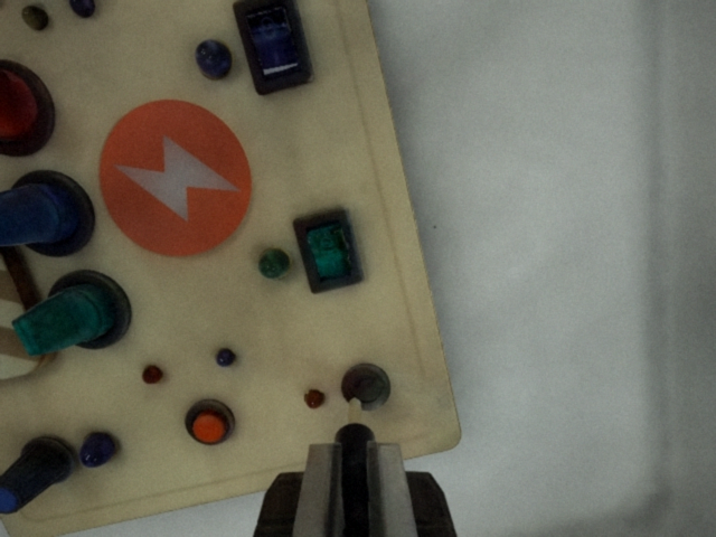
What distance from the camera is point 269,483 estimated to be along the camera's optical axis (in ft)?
0.42

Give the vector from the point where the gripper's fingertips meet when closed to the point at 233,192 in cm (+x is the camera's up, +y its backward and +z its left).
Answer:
(6.6, -2.1, 3.3)

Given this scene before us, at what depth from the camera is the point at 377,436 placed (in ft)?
0.41

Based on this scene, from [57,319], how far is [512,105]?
14.9 centimetres

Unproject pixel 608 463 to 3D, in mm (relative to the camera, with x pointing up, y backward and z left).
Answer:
(-78, -160, -100)

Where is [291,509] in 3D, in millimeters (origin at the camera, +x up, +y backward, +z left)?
(-42, -69, 11)

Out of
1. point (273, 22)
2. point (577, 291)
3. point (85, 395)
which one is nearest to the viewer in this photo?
point (273, 22)

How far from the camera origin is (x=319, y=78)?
0.10 meters

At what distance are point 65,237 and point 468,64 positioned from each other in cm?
13.1

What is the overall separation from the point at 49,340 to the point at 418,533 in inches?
3.83

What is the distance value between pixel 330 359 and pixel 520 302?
0.07 meters

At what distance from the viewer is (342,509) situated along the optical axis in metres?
0.07

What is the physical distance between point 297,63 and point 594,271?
0.12 metres

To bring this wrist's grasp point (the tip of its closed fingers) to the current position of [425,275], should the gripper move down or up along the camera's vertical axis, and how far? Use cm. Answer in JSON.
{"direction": "up", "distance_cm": 4.4}

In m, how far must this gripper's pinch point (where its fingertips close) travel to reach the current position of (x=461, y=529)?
0.11

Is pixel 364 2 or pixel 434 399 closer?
pixel 364 2

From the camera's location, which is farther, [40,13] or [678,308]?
[678,308]

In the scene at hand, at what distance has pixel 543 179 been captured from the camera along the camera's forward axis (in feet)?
0.45

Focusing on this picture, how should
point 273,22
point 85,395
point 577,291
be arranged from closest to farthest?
point 273,22, point 85,395, point 577,291

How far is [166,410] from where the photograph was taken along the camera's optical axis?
0.12 meters

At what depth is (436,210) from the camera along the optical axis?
140mm

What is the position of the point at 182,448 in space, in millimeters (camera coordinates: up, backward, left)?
(-55, -124, 54)

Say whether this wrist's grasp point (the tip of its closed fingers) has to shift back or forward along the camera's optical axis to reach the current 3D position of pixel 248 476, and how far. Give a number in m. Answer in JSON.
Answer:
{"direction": "forward", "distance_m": 0.039}

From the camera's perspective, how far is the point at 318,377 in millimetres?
119

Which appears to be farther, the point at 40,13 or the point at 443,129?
the point at 443,129

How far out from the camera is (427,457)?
0.524 feet

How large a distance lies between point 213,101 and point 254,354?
0.230 feet
